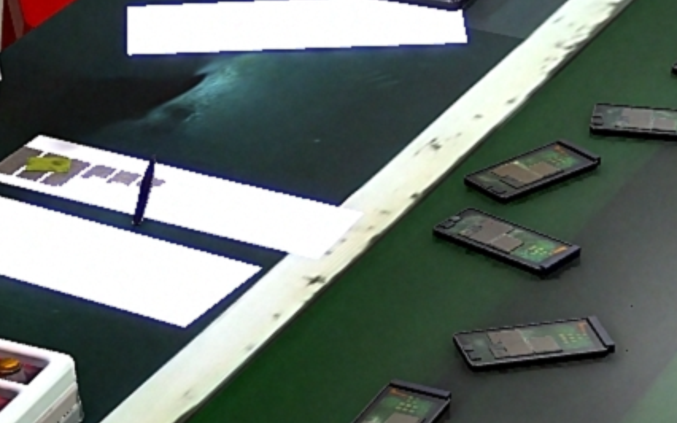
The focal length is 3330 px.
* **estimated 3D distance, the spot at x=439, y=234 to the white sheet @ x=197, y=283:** 0.21 m.
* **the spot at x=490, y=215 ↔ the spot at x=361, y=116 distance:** 0.22 m.
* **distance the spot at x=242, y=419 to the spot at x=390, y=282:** 0.24 m.
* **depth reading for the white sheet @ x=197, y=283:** 2.63 m.
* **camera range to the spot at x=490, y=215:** 2.74 m.
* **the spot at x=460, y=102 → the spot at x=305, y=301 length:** 0.39 m.
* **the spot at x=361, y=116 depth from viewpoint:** 2.91 m.
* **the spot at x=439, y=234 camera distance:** 2.71 m.
